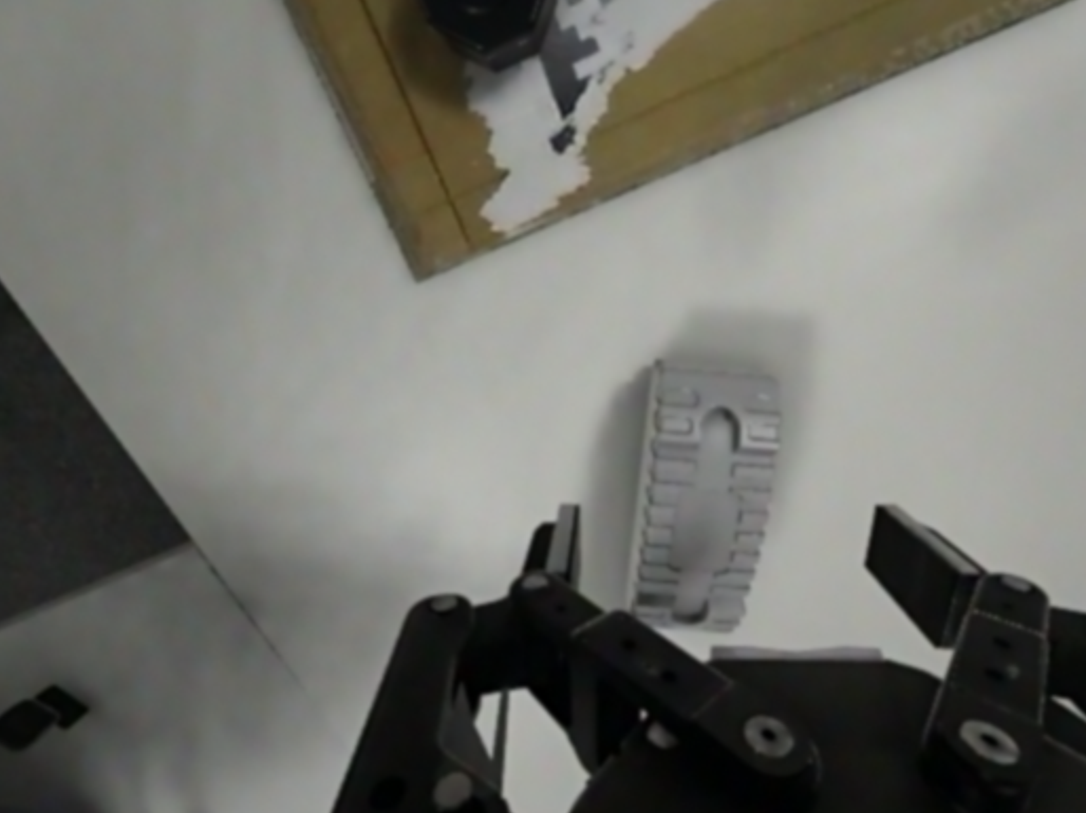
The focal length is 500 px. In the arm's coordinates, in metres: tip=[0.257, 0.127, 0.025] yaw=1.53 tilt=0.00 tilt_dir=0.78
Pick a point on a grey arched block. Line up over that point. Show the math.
Grey arched block: at (725, 431)
Spot straight below the gripper: (691, 459)
Gap right in the image ≈ 0.016 m
Gap up in the image ≈ 0.011 m
Image right, in the arm's axes = (cos(yaw), sin(yaw)) = (cos(1.53), sin(1.53)) = (0.041, 0.999)
Image up, in the arm's axes = (-sin(yaw), cos(yaw)) = (-0.999, 0.041)
Move = gap right * image right + gap up * image up = 0.016 * (0.041, 0.999) + 0.011 * (-0.999, 0.041) = (-0.010, 0.016) m
Goal = tip + move = (0.257, 0.127) + (-0.010, 0.016) = (0.247, 0.143) m
Distance to move = sqrt((-0.010)^2 + 0.016^2) = 0.019 m
Lined up already (within 0.02 m)? 0.019 < 0.02, so yes
